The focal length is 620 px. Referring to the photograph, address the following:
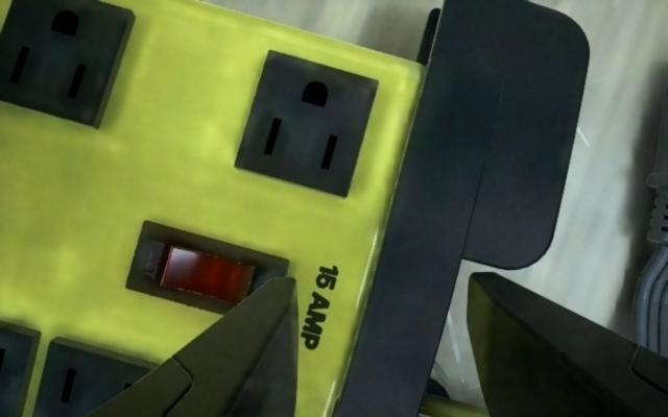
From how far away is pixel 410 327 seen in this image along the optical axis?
0.132m

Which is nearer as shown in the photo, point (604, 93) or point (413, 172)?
point (413, 172)

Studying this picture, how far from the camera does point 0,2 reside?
0.138 metres

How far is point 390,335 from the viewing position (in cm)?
13.2

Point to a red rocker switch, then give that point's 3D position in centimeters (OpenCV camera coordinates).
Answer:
(203, 278), at (-2.8, 1.5, 13.2)

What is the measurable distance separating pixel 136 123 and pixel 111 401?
86 millimetres

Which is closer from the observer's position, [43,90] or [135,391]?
[135,391]

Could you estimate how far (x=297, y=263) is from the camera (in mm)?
136

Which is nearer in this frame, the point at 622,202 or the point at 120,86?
the point at 120,86

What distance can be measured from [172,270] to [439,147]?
0.207ft

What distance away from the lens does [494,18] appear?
144 millimetres

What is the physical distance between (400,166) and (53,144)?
7.6 cm

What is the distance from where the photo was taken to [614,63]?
0.585 feet

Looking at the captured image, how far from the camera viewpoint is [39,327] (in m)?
0.136

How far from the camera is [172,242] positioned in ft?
0.437

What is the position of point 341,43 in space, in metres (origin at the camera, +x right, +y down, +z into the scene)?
(0.002, -0.038, 0.143)

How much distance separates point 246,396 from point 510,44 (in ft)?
0.352

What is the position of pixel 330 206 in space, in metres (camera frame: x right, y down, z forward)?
(-0.001, 0.000, 0.137)
